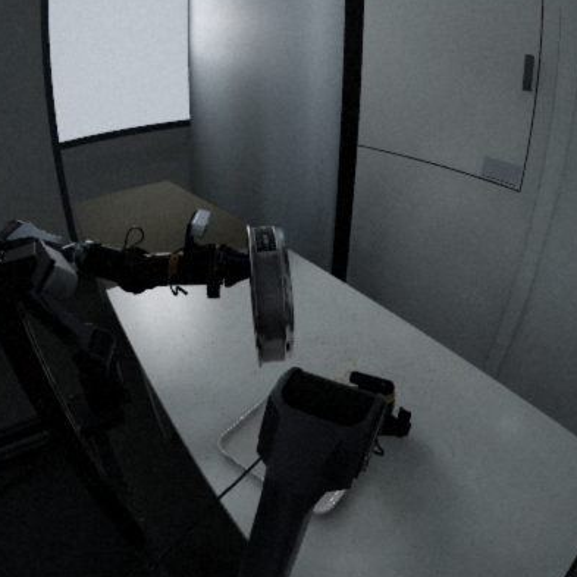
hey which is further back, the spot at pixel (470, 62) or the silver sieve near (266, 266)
That would be the spot at pixel (470, 62).
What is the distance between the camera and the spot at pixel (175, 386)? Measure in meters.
The camera is 0.825 m from the spot at pixel (175, 386).
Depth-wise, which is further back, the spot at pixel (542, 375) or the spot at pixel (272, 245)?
The spot at pixel (542, 375).
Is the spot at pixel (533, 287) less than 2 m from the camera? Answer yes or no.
yes
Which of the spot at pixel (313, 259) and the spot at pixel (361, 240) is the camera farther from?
The spot at pixel (313, 259), it's more distant.
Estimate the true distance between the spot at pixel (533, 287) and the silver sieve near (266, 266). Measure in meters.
Just about 1.043 m.
